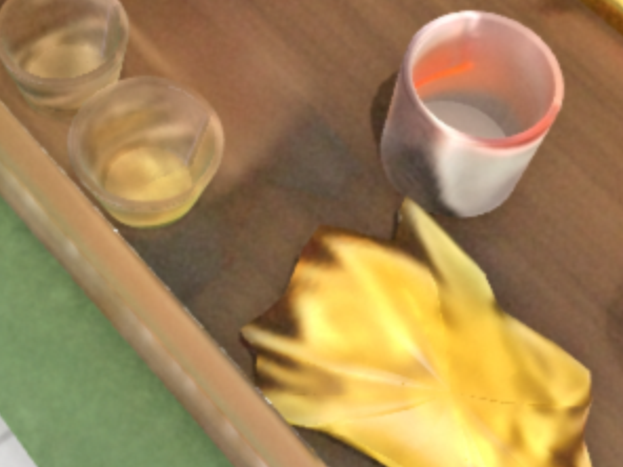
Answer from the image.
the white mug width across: 6.2 cm
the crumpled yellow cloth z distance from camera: 41.1 cm
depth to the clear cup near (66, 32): 49.2 cm
